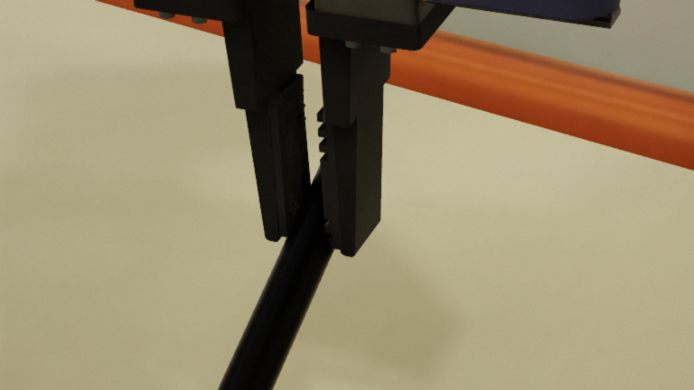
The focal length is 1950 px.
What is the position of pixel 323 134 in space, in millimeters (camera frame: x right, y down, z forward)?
(-5, -14, 439)

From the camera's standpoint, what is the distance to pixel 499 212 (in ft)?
2.233

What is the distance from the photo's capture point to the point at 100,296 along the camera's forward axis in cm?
63.5

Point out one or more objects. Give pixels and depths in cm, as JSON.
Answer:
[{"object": "black straw", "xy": [257, 341], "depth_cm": 43.8}]

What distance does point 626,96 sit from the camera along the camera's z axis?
75.7 cm

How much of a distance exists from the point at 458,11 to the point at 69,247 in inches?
9.33

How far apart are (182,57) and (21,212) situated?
16.4 centimetres

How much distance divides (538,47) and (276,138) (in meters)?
0.378

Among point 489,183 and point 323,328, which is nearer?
point 323,328

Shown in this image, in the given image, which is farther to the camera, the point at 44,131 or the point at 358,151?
the point at 44,131

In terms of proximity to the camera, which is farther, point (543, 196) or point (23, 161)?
point (23, 161)

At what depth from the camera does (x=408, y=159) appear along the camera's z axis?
2.387ft

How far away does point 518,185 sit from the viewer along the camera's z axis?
2.300ft

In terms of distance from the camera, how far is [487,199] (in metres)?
0.691

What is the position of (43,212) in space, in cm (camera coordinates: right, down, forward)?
(-10.9, 0.6, 69.9)

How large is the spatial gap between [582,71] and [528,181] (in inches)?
3.81

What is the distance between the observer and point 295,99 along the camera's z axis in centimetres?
45.1

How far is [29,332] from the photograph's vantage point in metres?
0.614
